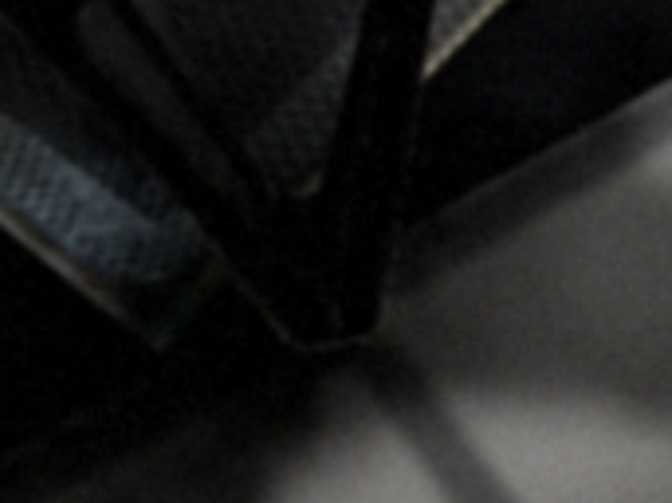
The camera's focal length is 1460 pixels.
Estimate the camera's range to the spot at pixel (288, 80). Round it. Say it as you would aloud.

nine inches

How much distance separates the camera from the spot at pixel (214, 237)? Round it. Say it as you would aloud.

eight inches

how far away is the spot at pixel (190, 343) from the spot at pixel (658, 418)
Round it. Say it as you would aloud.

three inches

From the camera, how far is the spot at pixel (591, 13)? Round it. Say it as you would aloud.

ten inches

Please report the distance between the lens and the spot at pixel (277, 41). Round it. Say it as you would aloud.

nine inches

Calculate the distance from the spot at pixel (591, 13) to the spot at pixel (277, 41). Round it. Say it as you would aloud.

two inches

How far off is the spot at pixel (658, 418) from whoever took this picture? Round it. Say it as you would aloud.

eight inches

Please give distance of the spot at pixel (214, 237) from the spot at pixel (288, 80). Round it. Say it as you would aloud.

two inches

